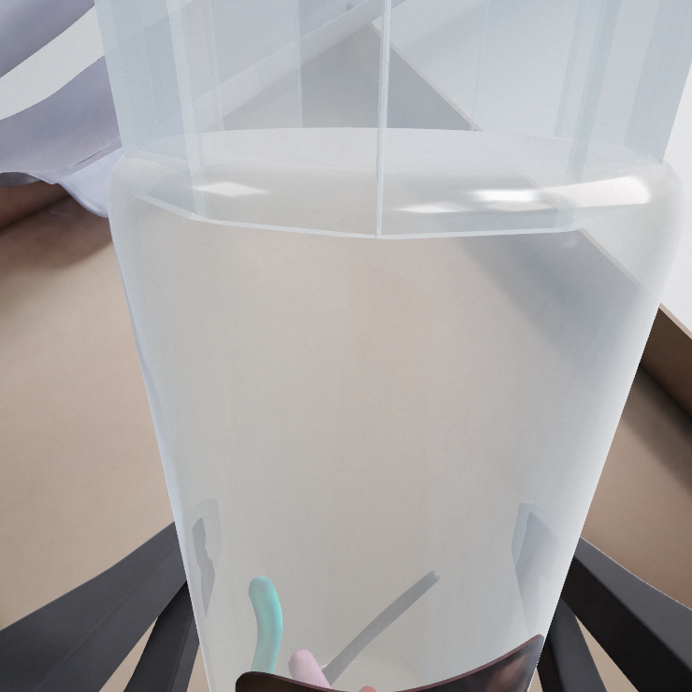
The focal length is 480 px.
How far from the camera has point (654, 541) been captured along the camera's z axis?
416mm

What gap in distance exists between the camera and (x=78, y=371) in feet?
1.503

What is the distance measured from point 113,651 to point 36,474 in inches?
17.03

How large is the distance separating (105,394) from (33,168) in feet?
0.756

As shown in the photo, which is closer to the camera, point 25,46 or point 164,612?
point 164,612

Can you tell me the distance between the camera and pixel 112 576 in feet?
0.246

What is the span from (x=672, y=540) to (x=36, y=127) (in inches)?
26.99

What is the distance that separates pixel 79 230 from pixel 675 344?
0.600 meters

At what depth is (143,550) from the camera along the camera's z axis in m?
0.084

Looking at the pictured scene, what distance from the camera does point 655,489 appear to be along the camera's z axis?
0.434 meters

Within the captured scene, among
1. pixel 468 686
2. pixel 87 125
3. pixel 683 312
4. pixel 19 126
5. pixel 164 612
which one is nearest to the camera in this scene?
pixel 468 686

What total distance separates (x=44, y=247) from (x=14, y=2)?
25.5 cm

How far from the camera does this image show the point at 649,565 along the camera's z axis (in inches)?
16.08

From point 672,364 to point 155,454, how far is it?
47.7 cm

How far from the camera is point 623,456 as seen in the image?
0.444 metres

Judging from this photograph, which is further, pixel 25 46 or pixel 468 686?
pixel 25 46

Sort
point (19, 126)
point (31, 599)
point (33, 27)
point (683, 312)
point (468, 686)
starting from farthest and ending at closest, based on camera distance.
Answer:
point (683, 312)
point (19, 126)
point (31, 599)
point (33, 27)
point (468, 686)

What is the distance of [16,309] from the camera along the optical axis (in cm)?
48.2

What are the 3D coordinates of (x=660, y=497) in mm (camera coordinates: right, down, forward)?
(280, 136, 431)

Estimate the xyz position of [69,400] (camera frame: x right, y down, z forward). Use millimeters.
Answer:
(-258, 51, 447)

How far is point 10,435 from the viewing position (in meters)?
0.433

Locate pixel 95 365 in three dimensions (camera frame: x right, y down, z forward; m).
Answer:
(-0.241, 0.019, 0.461)

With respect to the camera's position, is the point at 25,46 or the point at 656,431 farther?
the point at 656,431
